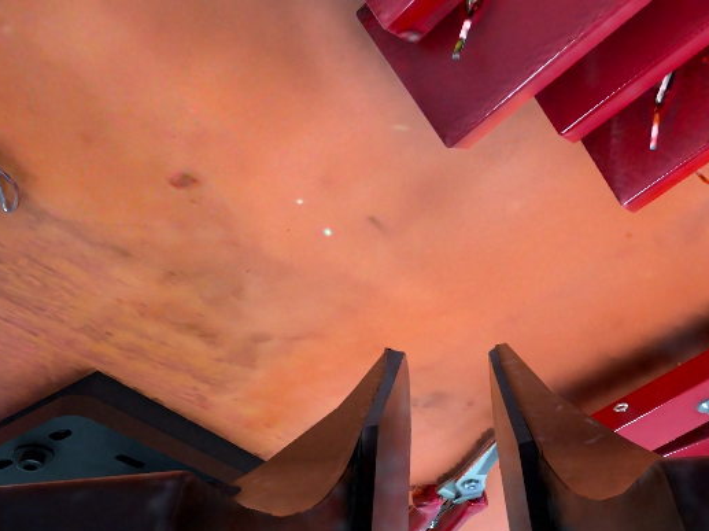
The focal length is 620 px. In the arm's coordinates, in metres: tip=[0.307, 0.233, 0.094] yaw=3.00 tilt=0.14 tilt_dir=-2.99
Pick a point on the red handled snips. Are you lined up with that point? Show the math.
Red handled snips: at (468, 489)
Where the gripper would land: (393, 119)
Error right in the picture ~ 0.018 m
Error up in the picture ~ -0.263 m
Picture right, in the arm's axes = (cos(yaw), sin(yaw)) = (cos(3.00), sin(3.00)) = (-0.990, 0.141)
Picture up, in the arm's axes = (-sin(yaw), cos(yaw)) = (-0.141, -0.990)
Move = error right * picture right + error up * picture up = 0.018 * (-0.990, 0.141) + (-0.263) * (-0.141, -0.990) = (0.019, 0.263) m
New position = tip + move = (0.307, 0.233) + (0.019, 0.263) = (0.326, 0.496) m
Length of the move = sqrt(0.019**2 + 0.263**2) = 0.264 m
Lined up (within 0.02 m)? 0.264 >= 0.02, so no
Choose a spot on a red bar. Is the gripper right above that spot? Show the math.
Red bar: at (663, 417)
Where the gripper would land: (393, 119)
Error right in the picture ~ 0.116 m
Error up in the picture ~ -0.169 m
Picture right, in the arm's axes = (cos(yaw), sin(yaw)) = (cos(3.00), sin(3.00)) = (-0.990, 0.141)
Picture up, in the arm's axes = (-sin(yaw), cos(yaw)) = (-0.141, -0.990)
Move = error right * picture right + error up * picture up = 0.116 * (-0.990, 0.141) + (-0.169) * (-0.141, -0.990) = (-0.091, 0.184) m
New position = tip + move = (0.307, 0.233) + (-0.091, 0.184) = (0.216, 0.417) m
Length of the move = sqrt((-0.091)**2 + 0.184**2) = 0.205 m
Lined up (within 0.02 m)? 0.205 >= 0.02, so no
